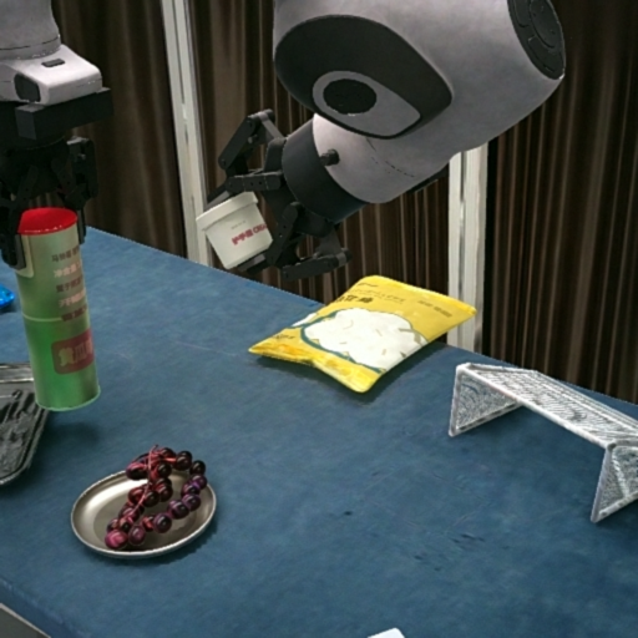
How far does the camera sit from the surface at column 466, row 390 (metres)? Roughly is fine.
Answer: 1.14 m
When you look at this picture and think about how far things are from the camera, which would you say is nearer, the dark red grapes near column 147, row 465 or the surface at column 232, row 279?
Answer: The dark red grapes near column 147, row 465
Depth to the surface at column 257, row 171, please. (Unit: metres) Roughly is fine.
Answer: 0.88 m
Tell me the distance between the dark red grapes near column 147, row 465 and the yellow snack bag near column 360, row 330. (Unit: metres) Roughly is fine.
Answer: 0.35 m
